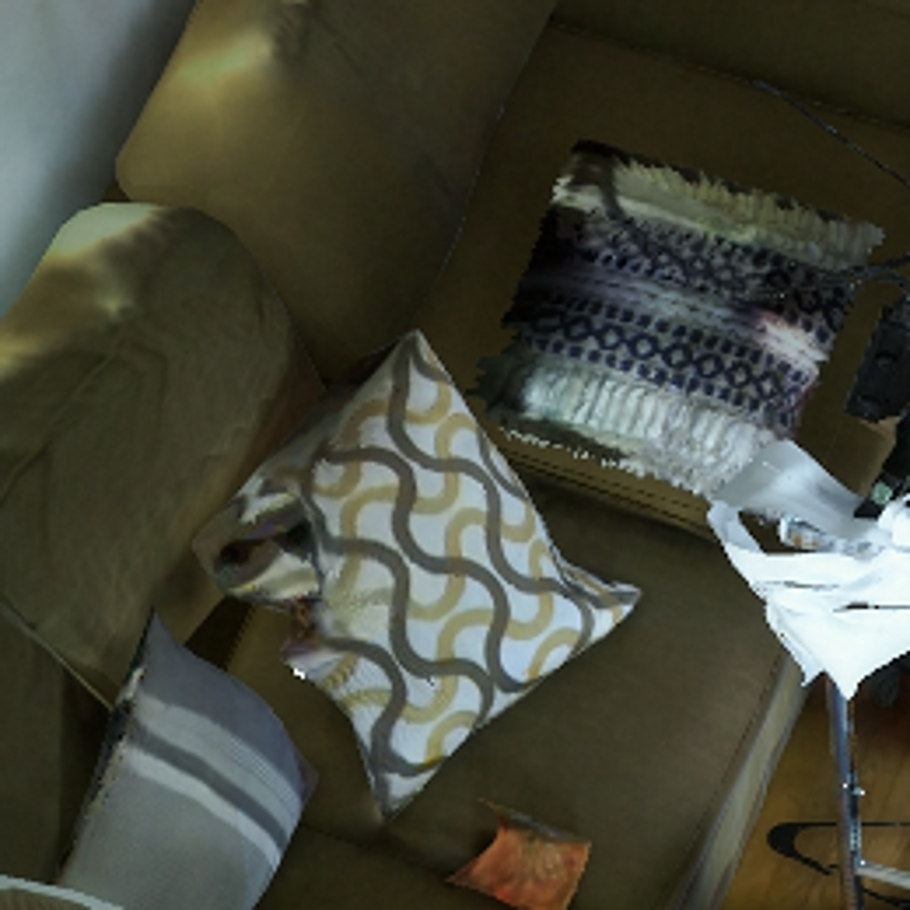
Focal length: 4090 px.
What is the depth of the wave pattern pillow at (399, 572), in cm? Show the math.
Real size: about 43.3 cm
Edges: (284, 437), (510, 703)
Size in the image = sqrt((510 - 284)^2 + (703 - 437)^2) = 349 px
Depth = focal length * real size / size in the image = 4090 * 43.3 / 349 = 507.4 cm
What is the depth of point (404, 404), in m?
5.090
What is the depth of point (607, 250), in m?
5.331
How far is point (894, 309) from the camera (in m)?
3.854
